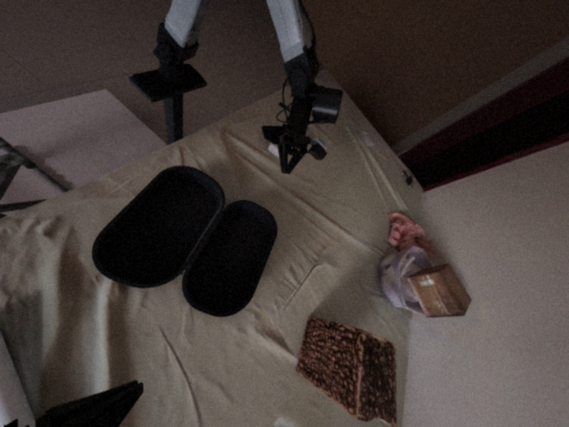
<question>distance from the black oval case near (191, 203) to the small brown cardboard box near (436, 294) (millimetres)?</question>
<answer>882 millimeters.</answer>
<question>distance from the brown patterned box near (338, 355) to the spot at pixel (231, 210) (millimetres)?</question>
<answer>458 millimeters.</answer>
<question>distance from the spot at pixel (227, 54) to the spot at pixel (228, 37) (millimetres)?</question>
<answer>240 millimeters.</answer>
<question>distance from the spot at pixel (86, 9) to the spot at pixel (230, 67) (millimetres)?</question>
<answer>848 millimeters.</answer>
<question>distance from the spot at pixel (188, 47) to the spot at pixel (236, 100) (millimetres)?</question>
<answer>1061 millimeters.</answer>
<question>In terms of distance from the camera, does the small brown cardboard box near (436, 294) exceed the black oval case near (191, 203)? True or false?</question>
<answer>True.</answer>
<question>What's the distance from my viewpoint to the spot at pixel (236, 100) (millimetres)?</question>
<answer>1378 millimeters.</answer>
